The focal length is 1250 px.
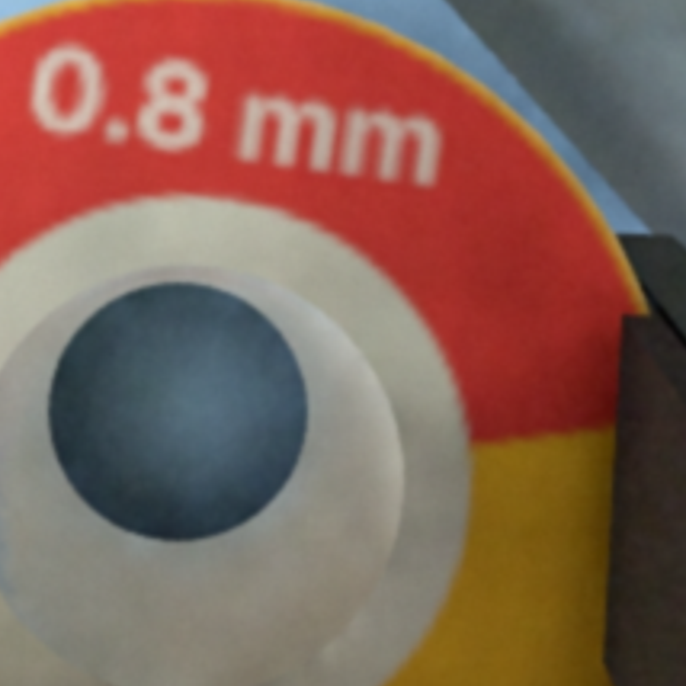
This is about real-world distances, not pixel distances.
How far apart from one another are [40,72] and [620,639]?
40 millimetres

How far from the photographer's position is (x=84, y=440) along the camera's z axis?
0.11 m

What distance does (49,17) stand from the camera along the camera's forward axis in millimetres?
61

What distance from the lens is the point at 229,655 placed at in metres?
0.07

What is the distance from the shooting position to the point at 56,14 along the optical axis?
0.06 meters

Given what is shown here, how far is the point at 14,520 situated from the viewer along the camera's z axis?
0.07m

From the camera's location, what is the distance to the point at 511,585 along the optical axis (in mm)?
65

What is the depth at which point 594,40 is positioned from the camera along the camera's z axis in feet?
0.36

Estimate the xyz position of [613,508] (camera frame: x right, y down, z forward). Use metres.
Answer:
(0.013, 0.008, 0.065)

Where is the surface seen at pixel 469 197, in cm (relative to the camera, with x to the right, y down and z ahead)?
(0.6, -0.7, 6.4)

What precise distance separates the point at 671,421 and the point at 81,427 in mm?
62

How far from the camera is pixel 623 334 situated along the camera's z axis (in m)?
0.07

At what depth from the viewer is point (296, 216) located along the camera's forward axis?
0.206 ft

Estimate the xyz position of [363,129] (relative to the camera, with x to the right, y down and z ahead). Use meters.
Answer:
(0.001, -0.011, 0.063)
